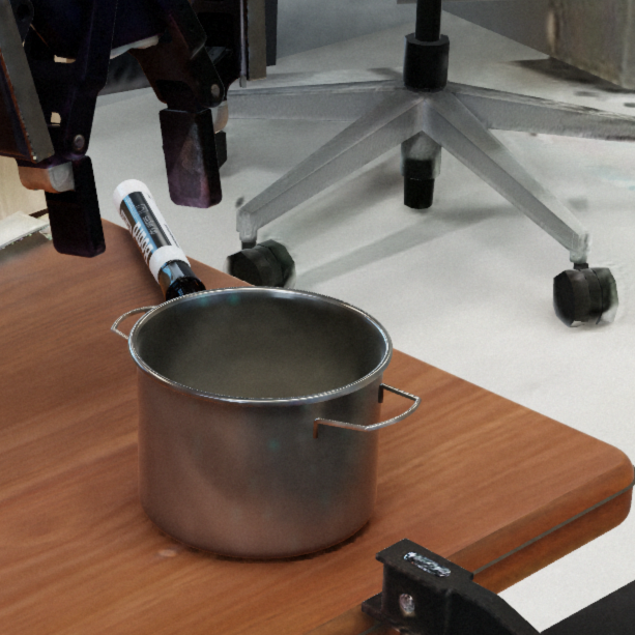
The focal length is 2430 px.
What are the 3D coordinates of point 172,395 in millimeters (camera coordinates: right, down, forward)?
(-52, 28, 868)

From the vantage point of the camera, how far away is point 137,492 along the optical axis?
3.050ft

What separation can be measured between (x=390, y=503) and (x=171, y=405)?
10.6 cm

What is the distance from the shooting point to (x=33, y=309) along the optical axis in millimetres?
1074

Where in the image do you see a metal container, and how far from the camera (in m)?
(281,478), 0.869 m

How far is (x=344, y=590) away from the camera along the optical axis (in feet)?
2.855

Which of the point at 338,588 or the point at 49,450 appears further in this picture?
the point at 49,450

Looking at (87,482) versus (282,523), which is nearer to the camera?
(282,523)

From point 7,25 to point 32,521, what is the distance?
0.629ft

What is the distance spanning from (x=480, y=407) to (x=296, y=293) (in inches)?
4.38

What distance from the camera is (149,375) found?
0.870 m

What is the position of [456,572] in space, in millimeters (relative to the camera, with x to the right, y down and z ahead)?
(48, 88, 837)

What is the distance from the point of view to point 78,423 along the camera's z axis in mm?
979

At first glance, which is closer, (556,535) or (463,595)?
(463,595)

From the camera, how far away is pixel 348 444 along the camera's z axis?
34.55 inches

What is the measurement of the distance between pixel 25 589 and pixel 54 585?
11mm

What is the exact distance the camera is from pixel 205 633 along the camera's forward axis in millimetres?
842

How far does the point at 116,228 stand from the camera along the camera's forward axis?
3.795 ft
